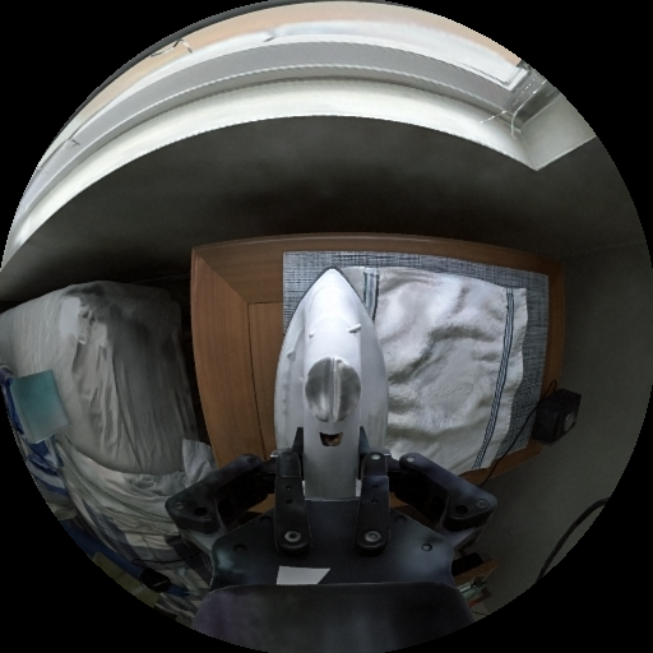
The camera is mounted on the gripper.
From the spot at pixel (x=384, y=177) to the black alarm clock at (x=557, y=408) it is 46.0 centimetres.
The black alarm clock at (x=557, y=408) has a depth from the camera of 22.5 centimetres.
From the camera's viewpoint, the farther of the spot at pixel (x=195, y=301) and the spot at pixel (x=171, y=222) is the spot at pixel (x=171, y=222).
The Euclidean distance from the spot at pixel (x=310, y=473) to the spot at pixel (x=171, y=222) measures 44.1 centimetres.
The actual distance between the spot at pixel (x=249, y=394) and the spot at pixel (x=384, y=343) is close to 17.6 centimetres.
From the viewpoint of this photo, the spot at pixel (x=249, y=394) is 26.5 centimetres away.
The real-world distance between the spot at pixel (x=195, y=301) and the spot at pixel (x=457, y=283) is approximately 33.0 centimetres.
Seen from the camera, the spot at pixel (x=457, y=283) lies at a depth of 24.9 centimetres.
